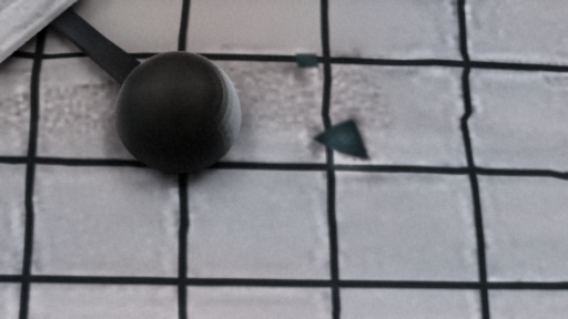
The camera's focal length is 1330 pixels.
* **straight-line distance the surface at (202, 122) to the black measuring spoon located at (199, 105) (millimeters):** 5
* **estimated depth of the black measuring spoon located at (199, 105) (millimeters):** 410
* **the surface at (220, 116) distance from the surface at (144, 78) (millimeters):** 26
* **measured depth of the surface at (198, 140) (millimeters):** 412
